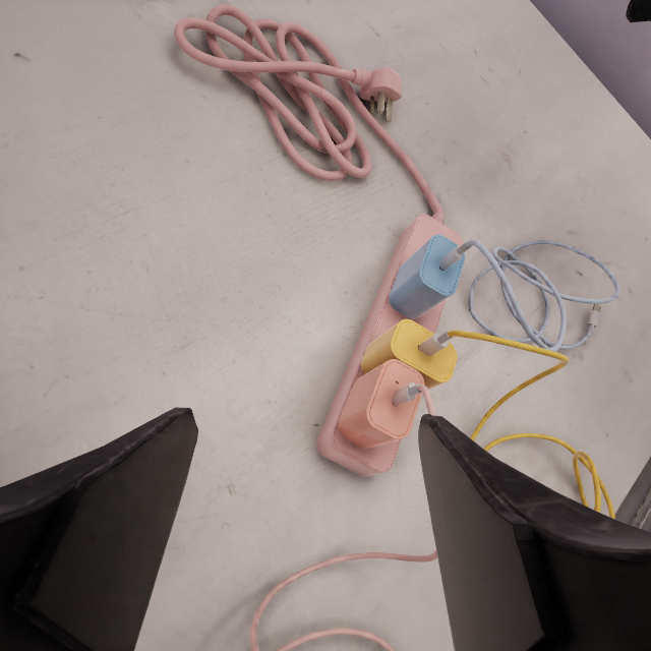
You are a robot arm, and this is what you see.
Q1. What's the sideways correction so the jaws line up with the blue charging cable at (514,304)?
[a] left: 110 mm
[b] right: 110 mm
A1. b

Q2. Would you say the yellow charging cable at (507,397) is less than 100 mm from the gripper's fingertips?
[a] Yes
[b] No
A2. b

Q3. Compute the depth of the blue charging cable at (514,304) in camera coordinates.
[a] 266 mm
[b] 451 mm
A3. a

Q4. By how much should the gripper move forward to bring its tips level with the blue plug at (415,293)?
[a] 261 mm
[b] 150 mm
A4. b

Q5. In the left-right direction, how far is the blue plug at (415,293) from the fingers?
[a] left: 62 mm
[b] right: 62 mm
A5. b

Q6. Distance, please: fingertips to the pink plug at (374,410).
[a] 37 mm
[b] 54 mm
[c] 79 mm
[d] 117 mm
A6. d

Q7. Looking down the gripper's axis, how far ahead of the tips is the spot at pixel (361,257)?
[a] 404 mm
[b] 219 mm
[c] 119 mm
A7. b

